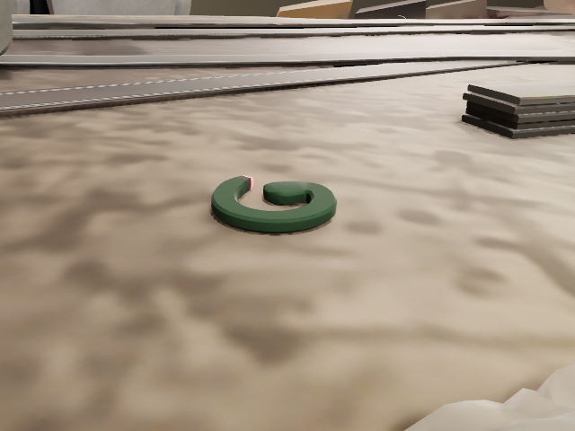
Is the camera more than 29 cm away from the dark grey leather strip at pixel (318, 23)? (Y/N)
Y
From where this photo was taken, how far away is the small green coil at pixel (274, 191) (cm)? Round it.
19 cm
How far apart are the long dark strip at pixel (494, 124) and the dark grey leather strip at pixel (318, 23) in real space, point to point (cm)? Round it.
43 cm
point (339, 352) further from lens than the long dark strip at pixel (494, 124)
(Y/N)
N
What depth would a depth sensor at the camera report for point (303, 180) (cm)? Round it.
22 cm
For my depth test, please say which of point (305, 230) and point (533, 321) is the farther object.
point (305, 230)
